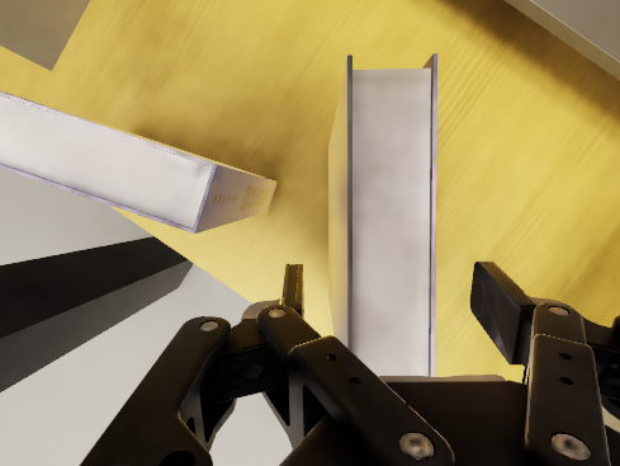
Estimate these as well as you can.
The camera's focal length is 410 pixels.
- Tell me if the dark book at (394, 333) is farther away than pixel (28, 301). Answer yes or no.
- No
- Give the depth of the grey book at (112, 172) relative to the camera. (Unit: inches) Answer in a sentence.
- The grey book at (112, 172) is at a depth of 7.4 in.
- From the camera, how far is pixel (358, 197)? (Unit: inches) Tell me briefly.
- The distance between the lens and pixel (358, 197) is 6.6 in.
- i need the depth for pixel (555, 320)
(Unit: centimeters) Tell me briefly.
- Pixel (555, 320) appears at a camera distance of 11.1 cm.
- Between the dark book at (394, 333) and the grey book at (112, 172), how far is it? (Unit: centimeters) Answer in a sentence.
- The Euclidean distance from the grey book at (112, 172) to the dark book at (394, 333) measures 14.7 cm.
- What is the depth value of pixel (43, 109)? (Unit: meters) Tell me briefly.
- The camera sees pixel (43, 109) at a depth of 0.185 m.
